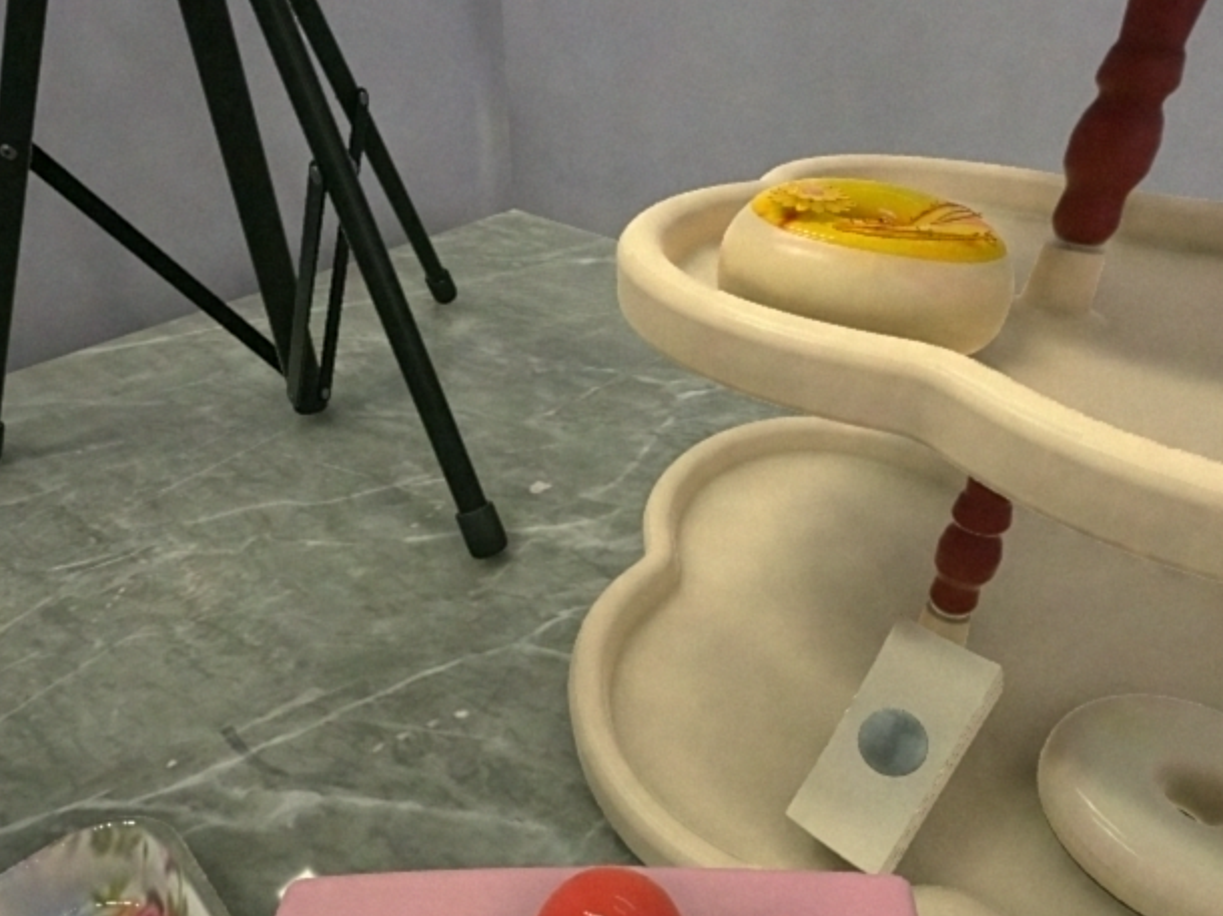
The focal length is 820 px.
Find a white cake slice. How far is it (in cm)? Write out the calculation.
Location: (931, 720)
Endpoints: (836, 851), (956, 644)
Span in the image = √((956 - 836)² + (851 - 644)²) = 239 px
True span ≈ 6.3 cm
Distance = focal length · true span / span in the image = 820 · 6.3 / 239 = 21.6 cm
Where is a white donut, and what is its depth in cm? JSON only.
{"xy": [1117, 814], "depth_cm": 21.8}
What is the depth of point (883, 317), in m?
0.183
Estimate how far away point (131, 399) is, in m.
0.468
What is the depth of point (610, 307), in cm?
55.8
